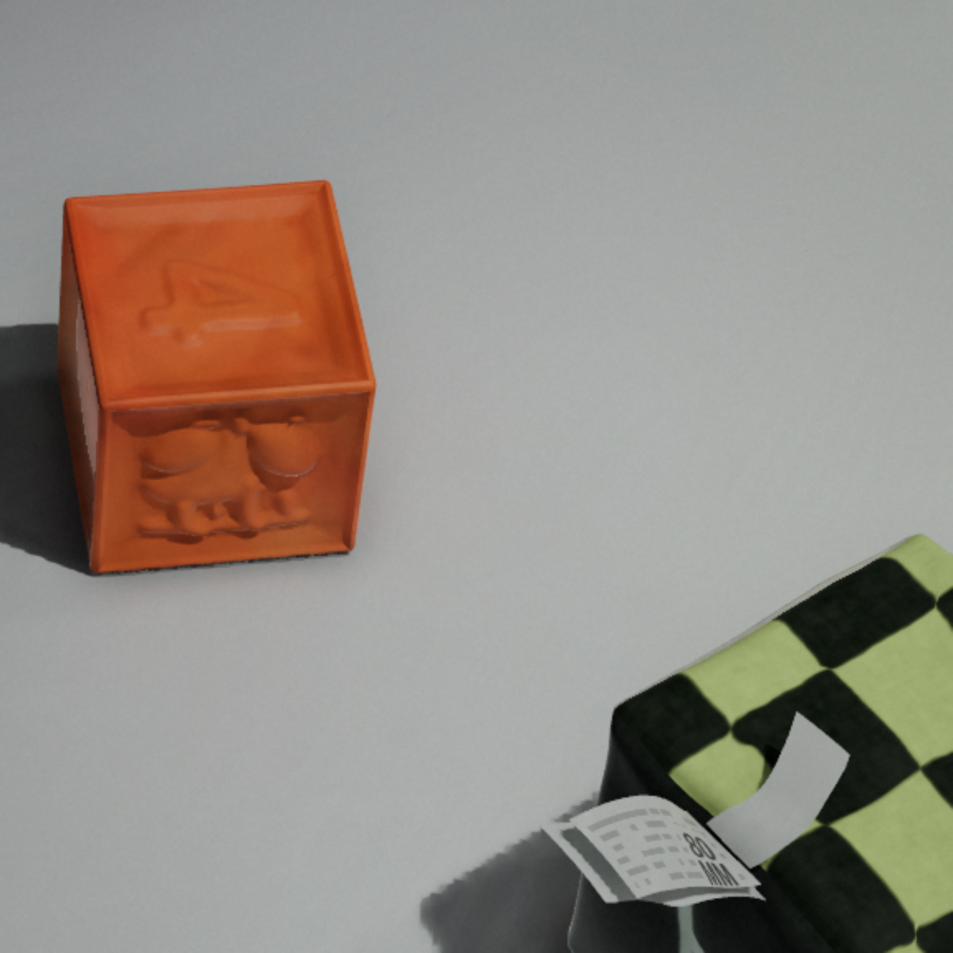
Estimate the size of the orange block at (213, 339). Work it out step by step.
True span ≈ 7.4 cm
Edges: (200, 188), (232, 560)
Span in the image = √((232 - 200)² + (560 - 188)²) = 373 px
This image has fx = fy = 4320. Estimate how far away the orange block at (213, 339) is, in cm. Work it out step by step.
Distance from the camera = focal length × true span / span in the image = 4320 × 7.4 / 373 = 85.7 cm
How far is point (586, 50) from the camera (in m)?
0.960
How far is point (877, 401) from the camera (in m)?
0.904
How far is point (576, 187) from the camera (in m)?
0.935
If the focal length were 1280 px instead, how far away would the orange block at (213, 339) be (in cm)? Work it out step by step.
Distance from the camera = focal length × true span / span in the image = 1280 × 7.4 / 373 = 25.4 cm
